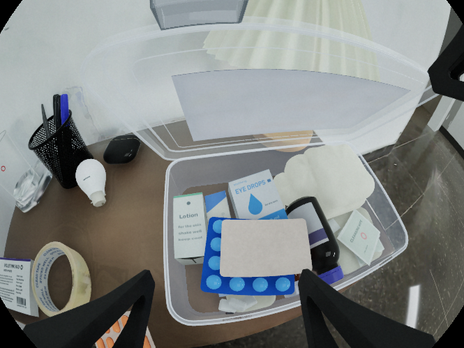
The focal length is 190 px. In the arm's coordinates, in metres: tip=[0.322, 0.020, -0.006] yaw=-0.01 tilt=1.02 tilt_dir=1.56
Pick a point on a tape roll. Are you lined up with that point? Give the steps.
Tape roll: pixel (49, 256)
Spot straight below the gripper: (226, 287)
Error right in the image ≈ -0.223 m
Error up in the image ≈ -0.012 m (as if seen from straight overhead; perspective puts the point's pixel above the landing spot)
Image right, in the arm's axes = (cos(yaw), sin(yaw)) = (cos(-0.01), sin(-0.01)) = (1.000, -0.010)
Image up, in the arm's axes = (-sin(yaw), cos(yaw)) = (0.010, 1.000)
Move = error right * image right + error up * image up = -0.223 * (1.000, -0.010) + (-0.012) * (0.010, 1.000) = (-0.223, -0.010) m
Target = tip + move = (0.322, 0.020) + (-0.223, -0.010) = (0.099, 0.010) m
Length of the move = sqrt((-0.223)^2 + (-0.010)^2) = 0.223 m
Lined up (within 0.02 m)? 0.223 >= 0.02, so no
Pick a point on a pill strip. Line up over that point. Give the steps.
Pill strip: pixel (288, 256)
Spot straight below the gripper: (226, 287)
Error right in the image ≈ 0.048 m
Error up in the image ≈ 0.022 m
Image right, in the arm's axes = (cos(yaw), sin(yaw)) = (cos(-0.01), sin(-0.01)) = (1.000, -0.010)
Image up, in the arm's axes = (-sin(yaw), cos(yaw)) = (0.010, 1.000)
Move = error right * image right + error up * image up = 0.048 * (1.000, -0.010) + 0.022 * (0.010, 1.000) = (0.048, 0.022) m
Target = tip + move = (0.322, 0.020) + (0.048, 0.022) = (0.370, 0.042) m
Length of the move = sqrt(0.048^2 + 0.022^2) = 0.053 m
Lined up before the move (within 0.02 m)? 0.053 >= 0.02, so no
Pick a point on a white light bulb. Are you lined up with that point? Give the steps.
White light bulb: pixel (88, 179)
Spot straight below the gripper: (226, 287)
Error right in the image ≈ -0.175 m
Error up in the image ≈ 0.095 m
Image right, in the arm's axes = (cos(yaw), sin(yaw)) = (cos(-0.01), sin(-0.01)) = (1.000, -0.010)
Image up, in the arm's axes = (-sin(yaw), cos(yaw)) = (0.010, 1.000)
Move = error right * image right + error up * image up = -0.175 * (1.000, -0.010) + 0.095 * (0.010, 1.000) = (-0.174, 0.097) m
Target = tip + move = (0.322, 0.020) + (-0.174, 0.097) = (0.148, 0.117) m
Length of the move = sqrt((-0.174)^2 + 0.097^2) = 0.199 m
Lined up (within 0.02 m)? 0.199 >= 0.02, so no
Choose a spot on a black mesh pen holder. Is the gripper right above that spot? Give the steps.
Black mesh pen holder: pixel (55, 135)
Spot straight below the gripper: (226, 287)
Error right in the image ≈ -0.223 m
Error up in the image ≈ 0.121 m
Image right, in the arm's axes = (cos(yaw), sin(yaw)) = (cos(-0.01), sin(-0.01)) = (1.000, -0.010)
Image up, in the arm's axes = (-sin(yaw), cos(yaw)) = (0.010, 1.000)
Move = error right * image right + error up * image up = -0.223 * (1.000, -0.010) + 0.121 * (0.010, 1.000) = (-0.222, 0.123) m
Target = tip + move = (0.322, 0.020) + (-0.222, 0.123) = (0.100, 0.143) m
Length of the move = sqrt((-0.222)^2 + 0.123^2) = 0.254 m
Lined up (within 0.02 m)? 0.254 >= 0.02, so no
